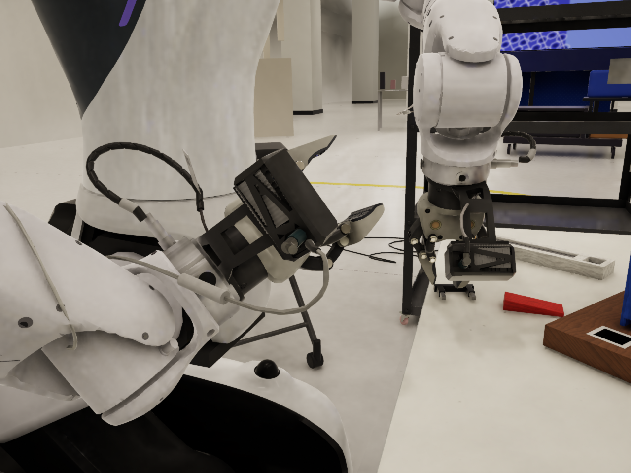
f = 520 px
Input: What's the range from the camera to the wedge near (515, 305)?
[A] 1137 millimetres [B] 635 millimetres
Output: B
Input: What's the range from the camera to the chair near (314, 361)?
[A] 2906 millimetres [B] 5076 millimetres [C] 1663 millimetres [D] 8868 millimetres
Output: C
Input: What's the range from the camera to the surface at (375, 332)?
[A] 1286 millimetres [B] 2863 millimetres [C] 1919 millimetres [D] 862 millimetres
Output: C
